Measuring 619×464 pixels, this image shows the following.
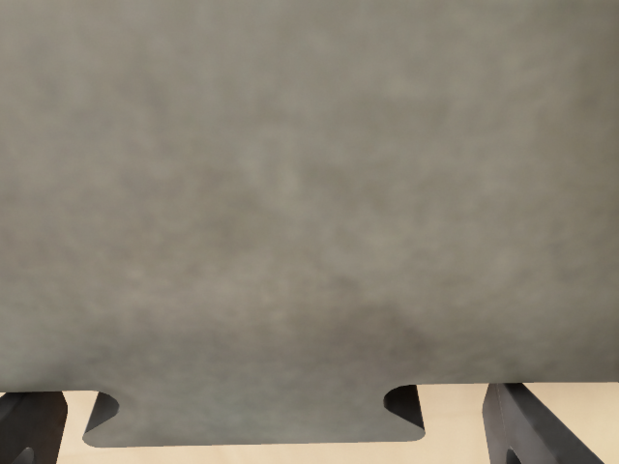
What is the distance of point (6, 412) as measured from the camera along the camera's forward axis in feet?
0.32

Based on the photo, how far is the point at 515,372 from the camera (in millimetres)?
98

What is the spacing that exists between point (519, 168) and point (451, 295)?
0.077 ft

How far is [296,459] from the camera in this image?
17.8 cm

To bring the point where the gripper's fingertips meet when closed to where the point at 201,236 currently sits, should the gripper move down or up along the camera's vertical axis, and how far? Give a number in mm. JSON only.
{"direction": "up", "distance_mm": 32}

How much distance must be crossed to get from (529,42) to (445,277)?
1.41 inches

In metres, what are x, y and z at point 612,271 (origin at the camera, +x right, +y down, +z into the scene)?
(0.046, 0.006, 0.084)

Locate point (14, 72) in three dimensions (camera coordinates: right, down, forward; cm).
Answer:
(-3.3, -1.8, 6.3)

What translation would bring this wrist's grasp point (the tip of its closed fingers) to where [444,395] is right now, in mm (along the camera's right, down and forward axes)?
(46, 14, 40)

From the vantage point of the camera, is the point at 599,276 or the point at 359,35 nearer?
the point at 359,35

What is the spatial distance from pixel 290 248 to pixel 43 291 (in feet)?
0.13

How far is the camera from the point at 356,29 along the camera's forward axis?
6.1cm

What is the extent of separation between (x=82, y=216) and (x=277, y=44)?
36 mm

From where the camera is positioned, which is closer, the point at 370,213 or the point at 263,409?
the point at 370,213

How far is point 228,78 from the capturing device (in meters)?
0.06

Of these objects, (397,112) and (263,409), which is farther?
(263,409)

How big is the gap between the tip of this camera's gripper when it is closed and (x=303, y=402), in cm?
1.7

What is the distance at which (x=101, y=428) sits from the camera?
107mm

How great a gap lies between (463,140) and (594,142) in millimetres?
17

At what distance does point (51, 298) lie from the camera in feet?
0.28

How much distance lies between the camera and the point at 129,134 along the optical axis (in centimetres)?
6.8

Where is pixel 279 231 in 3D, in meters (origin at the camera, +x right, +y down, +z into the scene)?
(-0.004, 0.000, 0.078)

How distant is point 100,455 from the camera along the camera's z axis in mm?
175

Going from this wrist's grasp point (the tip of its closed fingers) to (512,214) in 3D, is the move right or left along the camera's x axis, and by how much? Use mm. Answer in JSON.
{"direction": "right", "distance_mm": 35}

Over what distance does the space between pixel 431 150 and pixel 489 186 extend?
1.0 cm
